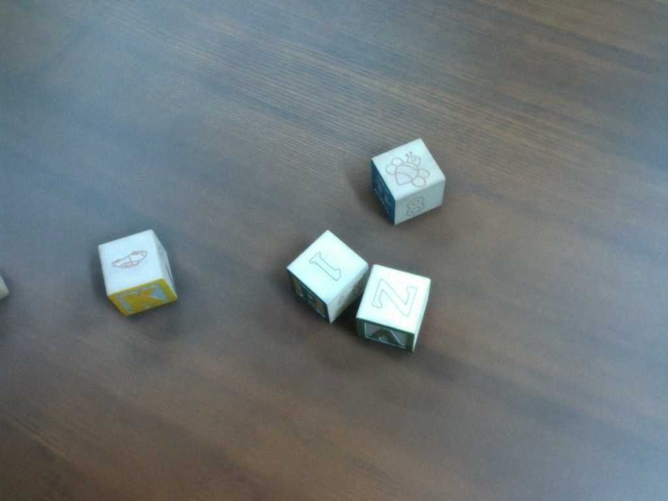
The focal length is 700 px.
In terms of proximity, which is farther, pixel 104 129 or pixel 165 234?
pixel 104 129

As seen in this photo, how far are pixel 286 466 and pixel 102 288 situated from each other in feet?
0.467

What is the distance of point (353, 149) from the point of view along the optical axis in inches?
16.56

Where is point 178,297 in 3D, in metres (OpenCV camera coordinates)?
(-0.085, 0.026, 0.384)

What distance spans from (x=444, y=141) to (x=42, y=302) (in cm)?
24.7

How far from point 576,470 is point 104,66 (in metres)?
0.370

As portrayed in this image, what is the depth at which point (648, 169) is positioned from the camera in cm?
40.2

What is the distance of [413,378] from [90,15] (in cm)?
33.1

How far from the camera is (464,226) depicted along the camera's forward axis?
0.393 metres

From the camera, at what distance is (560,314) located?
36.7 cm

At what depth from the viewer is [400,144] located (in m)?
0.420

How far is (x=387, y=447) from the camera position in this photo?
1.124 ft

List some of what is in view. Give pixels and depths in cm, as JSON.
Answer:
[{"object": "block", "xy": [382, 304], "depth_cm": 34.4}]

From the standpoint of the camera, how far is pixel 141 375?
0.366 m

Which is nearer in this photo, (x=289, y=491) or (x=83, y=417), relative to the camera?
(x=289, y=491)

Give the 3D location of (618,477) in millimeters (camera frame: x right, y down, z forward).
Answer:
(134, 106, 330)

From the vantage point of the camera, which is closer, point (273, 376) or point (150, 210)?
point (273, 376)

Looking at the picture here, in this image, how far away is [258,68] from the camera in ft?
1.484
